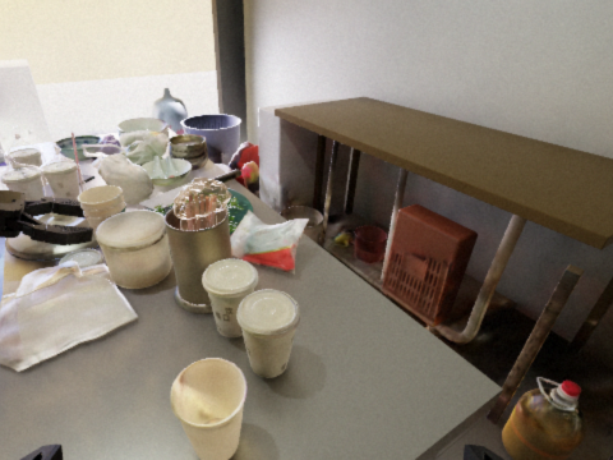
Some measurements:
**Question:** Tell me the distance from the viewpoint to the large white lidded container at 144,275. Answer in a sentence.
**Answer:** In this image, the depth of the large white lidded container at 144,275 is roughly 24.2 in.

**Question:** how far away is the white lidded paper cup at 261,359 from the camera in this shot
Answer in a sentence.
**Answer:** The camera is separated from the white lidded paper cup at 261,359 by 18.5 in.

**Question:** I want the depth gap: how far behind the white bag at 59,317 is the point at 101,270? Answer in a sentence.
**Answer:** Compared with the white bag at 59,317, the point at 101,270 is farther from the lens by 4.3 in.

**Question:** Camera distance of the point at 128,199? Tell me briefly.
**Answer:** The point at 128,199 sits 34.9 in from the camera.

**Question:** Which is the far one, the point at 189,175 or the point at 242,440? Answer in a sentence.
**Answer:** Of the pair the point at 189,175 and the point at 242,440, the one farther out is the point at 189,175.

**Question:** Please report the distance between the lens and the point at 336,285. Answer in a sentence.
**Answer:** The distance between the lens and the point at 336,285 is 26.7 in.

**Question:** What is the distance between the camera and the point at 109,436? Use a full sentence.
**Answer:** The distance from the camera to the point at 109,436 comes out to 16.1 in.

